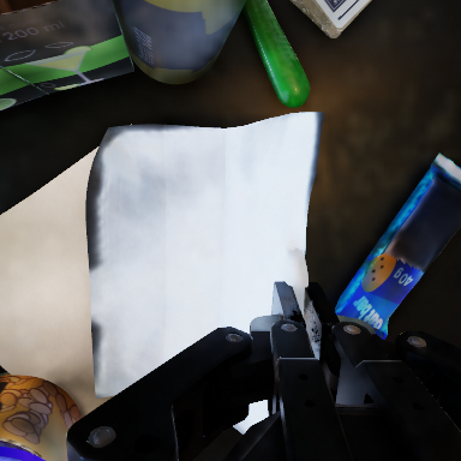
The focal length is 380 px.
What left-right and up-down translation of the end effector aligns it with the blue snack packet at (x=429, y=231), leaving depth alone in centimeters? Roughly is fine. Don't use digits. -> Eleven centimetres right, then zero centimetres up
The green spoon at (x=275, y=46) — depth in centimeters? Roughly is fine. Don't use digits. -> Twenty-four centimetres
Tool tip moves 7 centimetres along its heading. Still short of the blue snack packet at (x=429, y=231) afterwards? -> Yes
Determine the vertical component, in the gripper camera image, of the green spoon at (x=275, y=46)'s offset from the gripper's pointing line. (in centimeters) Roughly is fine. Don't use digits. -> Twelve centimetres up
